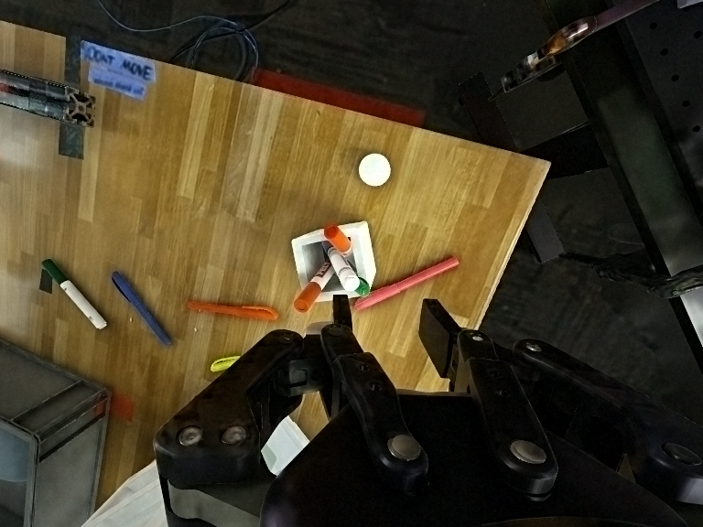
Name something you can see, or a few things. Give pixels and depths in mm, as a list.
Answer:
- pink marker (443,264): 392 mm

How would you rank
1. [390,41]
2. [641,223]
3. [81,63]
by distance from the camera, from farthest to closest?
[390,41] > [81,63] > [641,223]

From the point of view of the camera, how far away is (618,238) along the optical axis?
0.512 m

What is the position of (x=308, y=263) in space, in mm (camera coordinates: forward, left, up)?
(336, 47, -1)

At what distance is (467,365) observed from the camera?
0.352ft

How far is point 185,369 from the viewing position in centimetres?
48.3

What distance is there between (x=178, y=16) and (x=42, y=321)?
1.158m

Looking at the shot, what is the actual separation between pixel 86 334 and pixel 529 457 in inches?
25.40

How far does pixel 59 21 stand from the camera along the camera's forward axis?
3.852ft

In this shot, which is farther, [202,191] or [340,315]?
[202,191]

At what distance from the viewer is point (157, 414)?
1.664 ft

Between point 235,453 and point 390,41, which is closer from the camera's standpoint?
point 235,453

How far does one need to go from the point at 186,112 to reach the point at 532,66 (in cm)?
41.1

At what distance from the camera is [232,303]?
1.478 ft

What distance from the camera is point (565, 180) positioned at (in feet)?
3.467

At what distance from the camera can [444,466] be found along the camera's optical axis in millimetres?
74

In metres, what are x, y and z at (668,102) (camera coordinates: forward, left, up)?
(0.330, -0.290, 0.148)

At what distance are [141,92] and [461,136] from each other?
3.033ft
